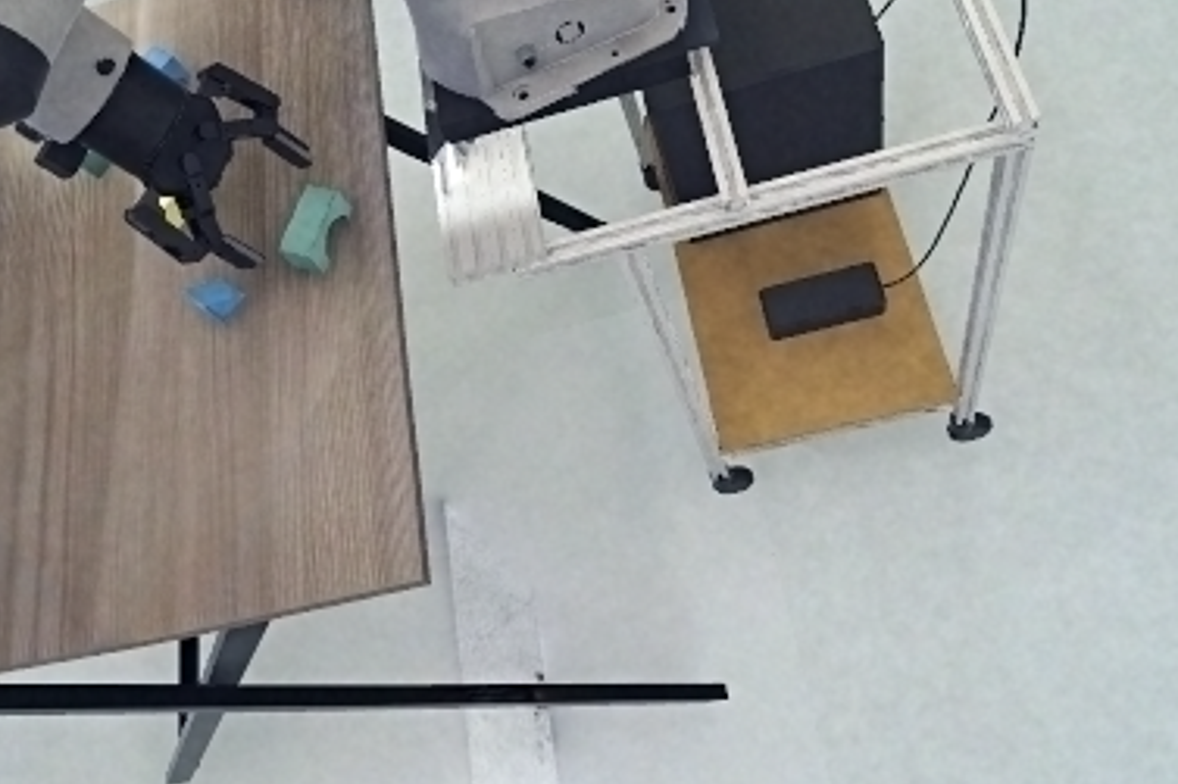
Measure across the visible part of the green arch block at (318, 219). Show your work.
Actual size ≈ 6.7 cm
Endpoints: (297, 268), (331, 191)
Size in pixels = √((331 - 297)² + (268 - 191)²) = 84 px
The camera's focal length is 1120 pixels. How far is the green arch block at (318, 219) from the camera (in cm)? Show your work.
Depth = focal length × actual size / size in pixels = 1120 × 6.7 / 84 = 89.3 cm
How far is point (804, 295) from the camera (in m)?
1.338
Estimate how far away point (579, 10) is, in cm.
84.0
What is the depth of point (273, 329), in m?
0.894
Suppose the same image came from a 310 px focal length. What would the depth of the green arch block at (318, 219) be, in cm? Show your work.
Depth = focal length × actual size / size in pixels = 310 × 6.7 / 84 = 24.7 cm
